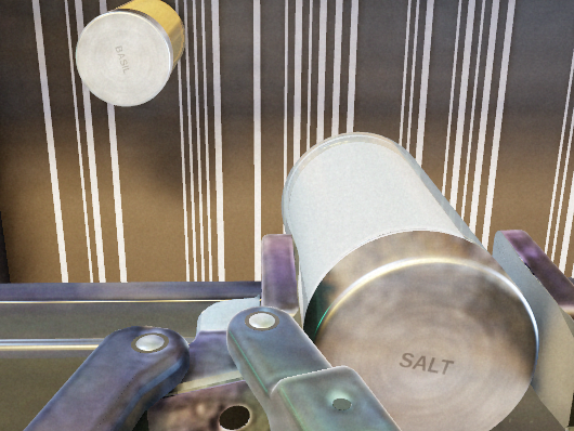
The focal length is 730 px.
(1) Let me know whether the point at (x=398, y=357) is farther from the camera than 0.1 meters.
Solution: Yes.
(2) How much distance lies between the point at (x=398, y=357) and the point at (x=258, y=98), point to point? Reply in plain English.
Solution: From the point at (x=398, y=357) to the point at (x=258, y=98) it is 0.319 meters.
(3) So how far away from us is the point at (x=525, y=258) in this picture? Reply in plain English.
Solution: The point at (x=525, y=258) lies at roughly 0.151 meters from the camera.
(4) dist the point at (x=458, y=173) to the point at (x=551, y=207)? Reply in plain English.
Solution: The point at (x=551, y=207) lies at a distance from the point at (x=458, y=173) of about 0.066 meters.
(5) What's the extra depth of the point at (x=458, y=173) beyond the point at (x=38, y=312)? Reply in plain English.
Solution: Depth-wise, the point at (x=458, y=173) exceeds the point at (x=38, y=312) by 0.194 meters.
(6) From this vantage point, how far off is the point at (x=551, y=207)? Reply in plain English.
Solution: The point at (x=551, y=207) is at a depth of 0.474 meters.
